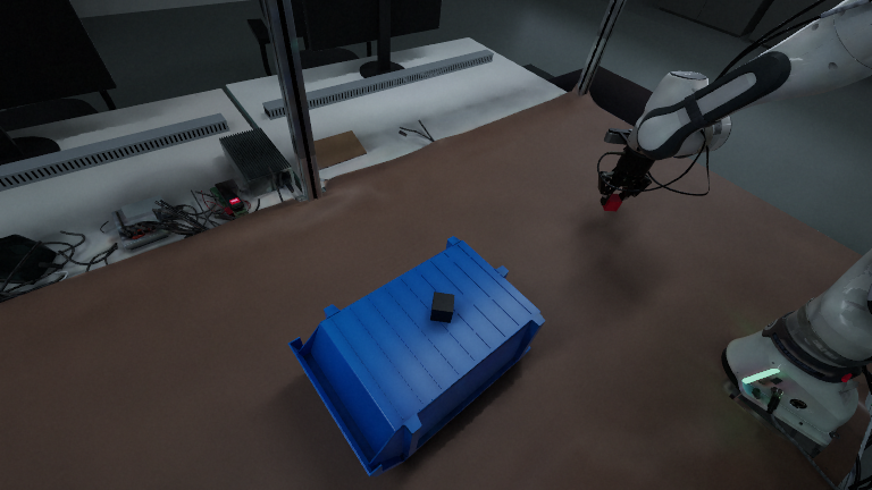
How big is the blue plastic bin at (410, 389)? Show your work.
Physical size ~ 38.9 cm
Opposite edges: (329, 412), (507, 273)
Size in pixels = sqrt((507 - 329)**2 + (412 - 273)**2) = 226 px
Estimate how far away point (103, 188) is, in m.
0.98
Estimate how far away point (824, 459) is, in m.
0.67
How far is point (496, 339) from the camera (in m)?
0.62
